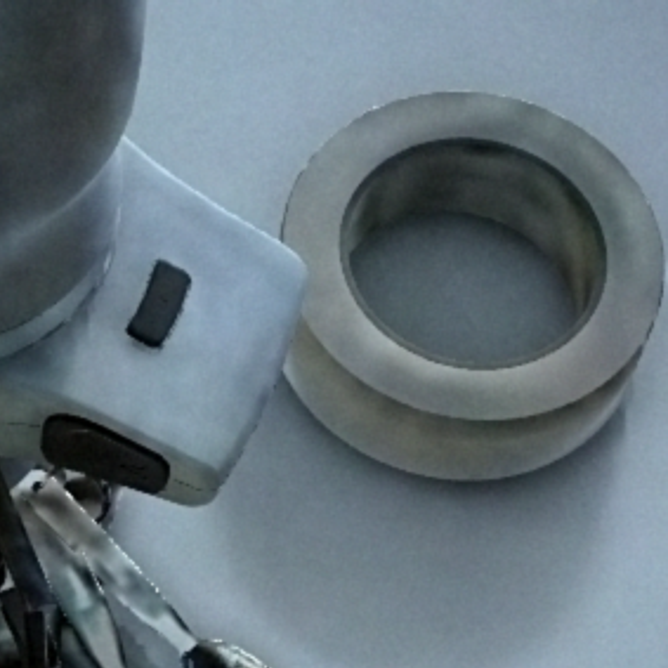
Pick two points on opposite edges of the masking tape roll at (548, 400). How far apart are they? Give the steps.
True span ~ 12.1 cm
Edges: (466, 90), (480, 478)
Span in pixels = sqrt((480 - 466)**2 + (478 - 90)**2) = 388 px
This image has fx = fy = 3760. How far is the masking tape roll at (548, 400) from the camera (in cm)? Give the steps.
Depth = focal length * true span / span in pixels = 3760 * 12.1 / 388 = 117.3 cm
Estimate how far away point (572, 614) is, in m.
1.116
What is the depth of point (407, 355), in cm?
110.7
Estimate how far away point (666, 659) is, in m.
1.110
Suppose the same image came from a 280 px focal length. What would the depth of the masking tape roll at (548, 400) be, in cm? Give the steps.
Depth = focal length * true span / span in pixels = 280 * 12.1 / 388 = 8.7 cm
